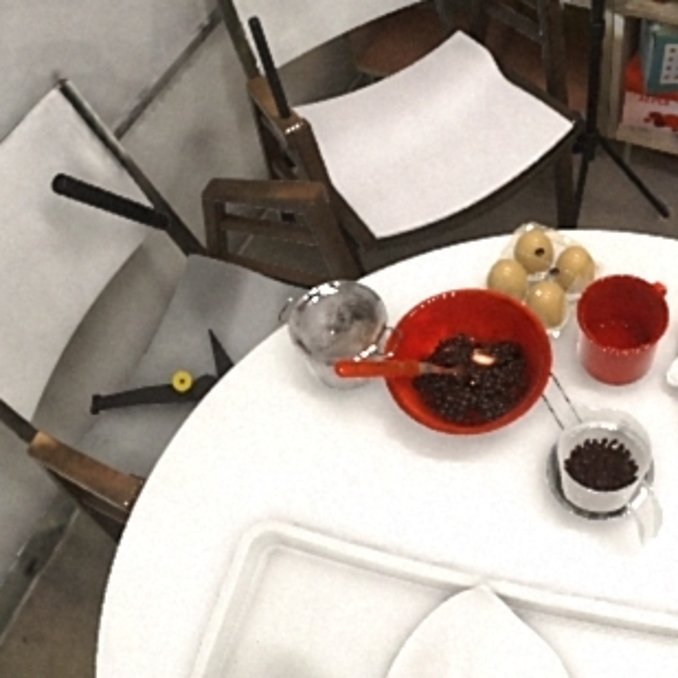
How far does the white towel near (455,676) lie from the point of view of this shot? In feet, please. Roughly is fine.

About 2ft.

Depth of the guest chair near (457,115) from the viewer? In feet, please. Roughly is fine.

5ft from the camera.

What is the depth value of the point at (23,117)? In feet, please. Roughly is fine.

Roughly 4ft from the viewpoint.

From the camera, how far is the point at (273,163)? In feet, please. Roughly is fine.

Its depth is about 5ft.

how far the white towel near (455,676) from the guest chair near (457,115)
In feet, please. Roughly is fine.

My estimate is 4ft.

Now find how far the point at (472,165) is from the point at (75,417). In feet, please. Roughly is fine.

Looks like 3ft.

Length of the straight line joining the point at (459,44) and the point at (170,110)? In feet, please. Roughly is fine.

2ft or so.

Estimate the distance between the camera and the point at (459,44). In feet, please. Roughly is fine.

The depth is 5ft.

